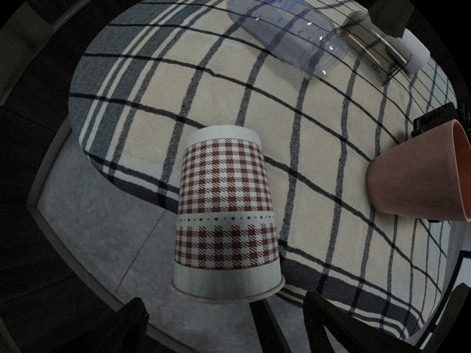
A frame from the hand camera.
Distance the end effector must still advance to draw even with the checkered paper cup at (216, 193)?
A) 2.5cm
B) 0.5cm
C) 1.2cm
A
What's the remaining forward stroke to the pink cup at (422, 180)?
1.0cm.
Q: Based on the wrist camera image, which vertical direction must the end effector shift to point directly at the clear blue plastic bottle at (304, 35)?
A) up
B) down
A
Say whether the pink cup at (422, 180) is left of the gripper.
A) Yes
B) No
B
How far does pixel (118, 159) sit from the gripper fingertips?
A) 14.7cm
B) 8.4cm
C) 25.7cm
A
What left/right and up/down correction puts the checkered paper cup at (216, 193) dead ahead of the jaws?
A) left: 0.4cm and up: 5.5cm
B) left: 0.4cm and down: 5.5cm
A
